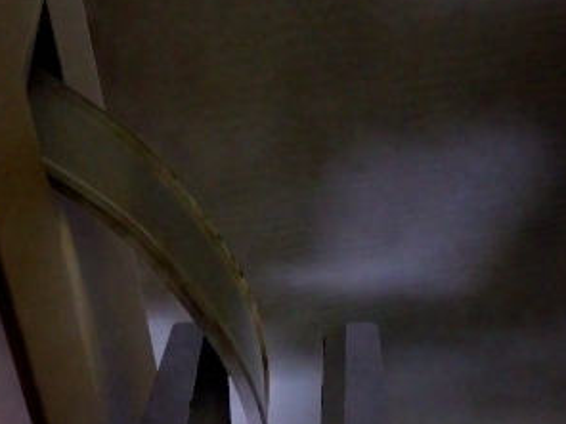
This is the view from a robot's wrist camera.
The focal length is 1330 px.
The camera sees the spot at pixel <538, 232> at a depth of 35 cm.
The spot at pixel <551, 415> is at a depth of 42 cm.
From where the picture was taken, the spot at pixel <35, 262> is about 13 cm away.
